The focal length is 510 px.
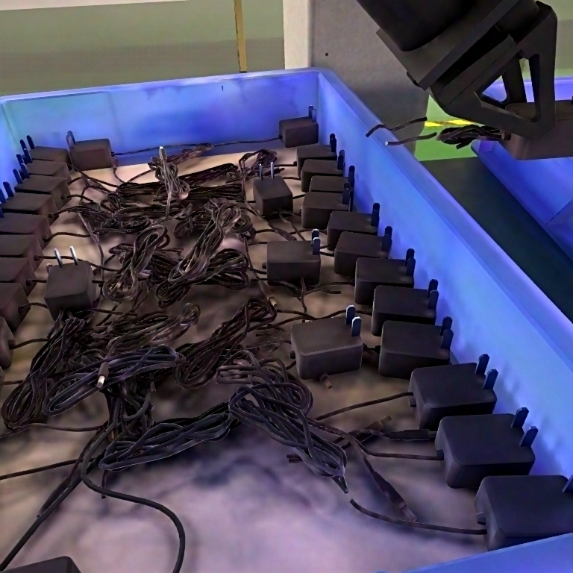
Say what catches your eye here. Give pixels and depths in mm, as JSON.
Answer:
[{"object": "adapter", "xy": [474, 457], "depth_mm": 285}]

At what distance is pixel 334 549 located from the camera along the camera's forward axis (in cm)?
27.5

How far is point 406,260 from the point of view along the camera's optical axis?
0.418 metres

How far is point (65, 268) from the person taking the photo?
43.4 cm

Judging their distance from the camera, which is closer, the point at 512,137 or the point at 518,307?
the point at 518,307

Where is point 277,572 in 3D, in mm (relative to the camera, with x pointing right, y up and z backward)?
(-5, -150, -266)

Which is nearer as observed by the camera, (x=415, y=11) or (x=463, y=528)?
(x=415, y=11)

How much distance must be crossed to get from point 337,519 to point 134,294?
20.4cm

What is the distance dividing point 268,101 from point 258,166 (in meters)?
0.109

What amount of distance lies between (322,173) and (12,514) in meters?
0.417

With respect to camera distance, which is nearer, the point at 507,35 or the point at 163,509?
the point at 507,35

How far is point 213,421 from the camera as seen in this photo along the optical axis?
0.310 meters

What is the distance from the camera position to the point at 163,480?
30.8 centimetres

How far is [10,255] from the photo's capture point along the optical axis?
45.3 centimetres

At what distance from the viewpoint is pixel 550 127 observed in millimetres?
311

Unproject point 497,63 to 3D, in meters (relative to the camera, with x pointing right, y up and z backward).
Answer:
(0.110, 0.116, -0.264)

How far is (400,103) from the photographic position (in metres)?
0.737

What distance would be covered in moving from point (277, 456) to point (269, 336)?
10.6 cm
